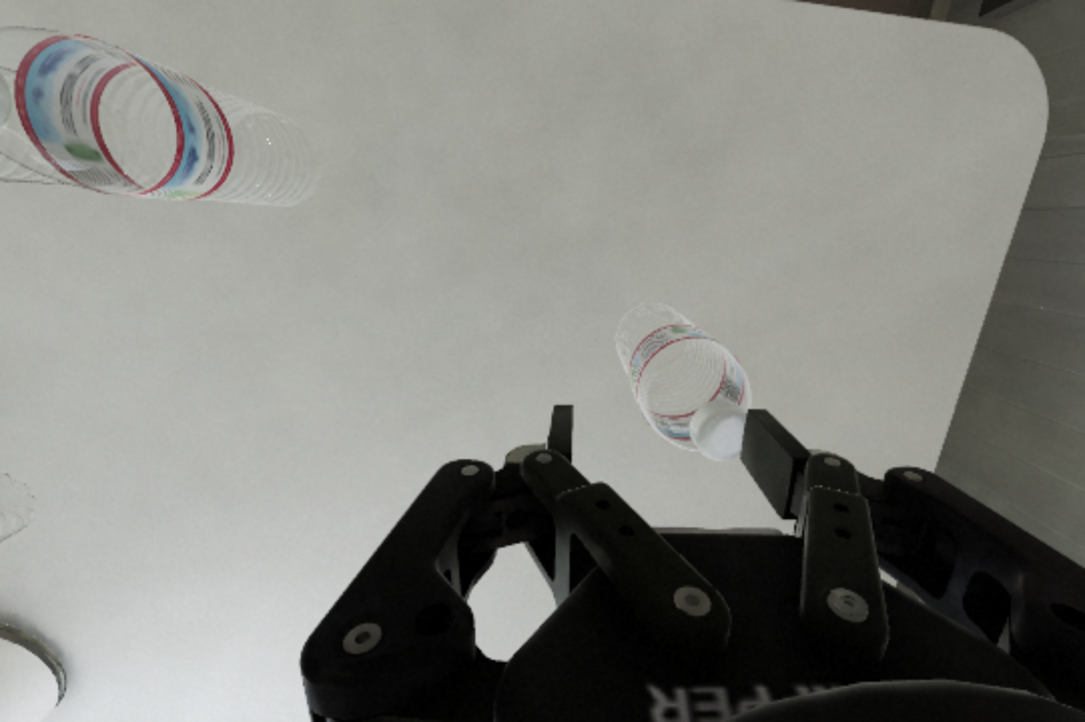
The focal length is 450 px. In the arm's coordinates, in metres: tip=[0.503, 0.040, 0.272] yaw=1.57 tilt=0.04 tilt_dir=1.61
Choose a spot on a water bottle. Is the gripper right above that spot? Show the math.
Water bottle: pixel (227, 153)
Where the gripper would land: (602, 311)
Gap right in the image: about -0.213 m
Gap up in the image: about 0.100 m
Image right, in the arm's axes = (cos(yaw), sin(yaw)) = (cos(1.57), sin(1.57)) = (0.001, 1.000)
Image up, in the arm's axes = (-sin(yaw), cos(yaw)) = (-1.000, 0.001)
Move = gap right * image right + gap up * image up = -0.213 * (0.001, 1.000) + 0.100 * (-1.000, 0.001) = (-0.100, -0.213) m
New position = tip + move = (0.503, 0.040) + (-0.100, -0.213) = (0.403, -0.173) m
Length of the move = sqrt((-0.100)^2 + (-0.213)^2) = 0.235 m
Lined up (within 0.02 m)? 0.235 >= 0.02, so no
